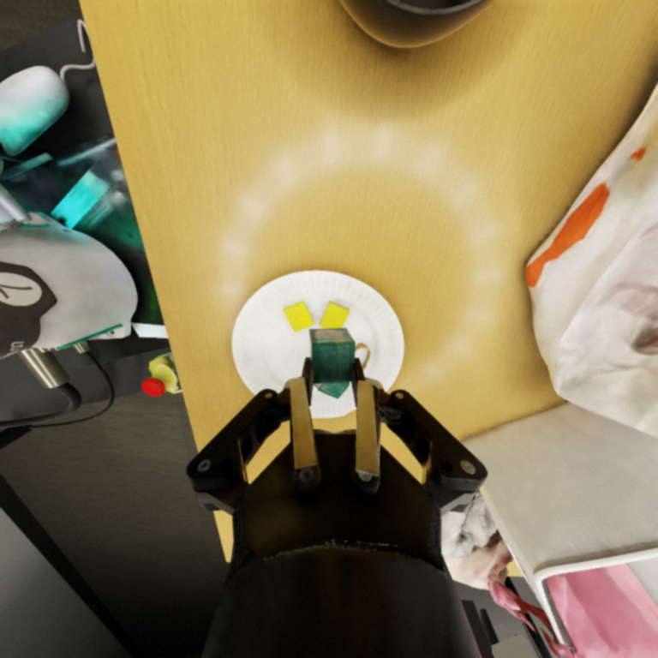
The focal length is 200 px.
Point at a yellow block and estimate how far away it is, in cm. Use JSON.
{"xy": [297, 323], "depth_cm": 25.4}
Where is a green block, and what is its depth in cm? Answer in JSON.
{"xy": [335, 343], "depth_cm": 15.8}
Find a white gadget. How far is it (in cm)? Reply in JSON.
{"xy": [40, 103], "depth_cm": 21.5}
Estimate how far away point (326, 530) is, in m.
0.073
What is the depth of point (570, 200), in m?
0.213
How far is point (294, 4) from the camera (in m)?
0.162
